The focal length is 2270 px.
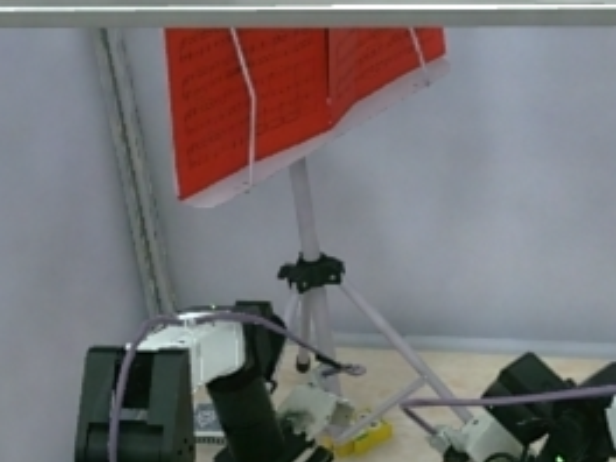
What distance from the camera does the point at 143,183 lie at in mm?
2746

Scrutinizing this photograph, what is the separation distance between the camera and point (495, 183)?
2.647m

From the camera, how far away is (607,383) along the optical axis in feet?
6.347

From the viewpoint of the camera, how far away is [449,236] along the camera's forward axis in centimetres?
270.3

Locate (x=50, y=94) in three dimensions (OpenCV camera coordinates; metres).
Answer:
(-0.290, -0.154, 2.552)

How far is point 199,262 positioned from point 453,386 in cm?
36.5

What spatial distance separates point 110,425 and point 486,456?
1.216ft

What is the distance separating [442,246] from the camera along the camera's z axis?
8.900 ft

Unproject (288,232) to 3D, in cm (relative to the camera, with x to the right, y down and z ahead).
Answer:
(-2.4, 0.1, 276.1)

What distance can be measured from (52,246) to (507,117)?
1.766 feet

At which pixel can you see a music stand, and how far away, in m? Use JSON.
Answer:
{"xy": [311, 271], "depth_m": 2.435}

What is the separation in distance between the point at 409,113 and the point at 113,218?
390 mm

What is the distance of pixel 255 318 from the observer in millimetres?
2140

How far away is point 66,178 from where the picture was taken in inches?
102.45

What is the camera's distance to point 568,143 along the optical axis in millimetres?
2594
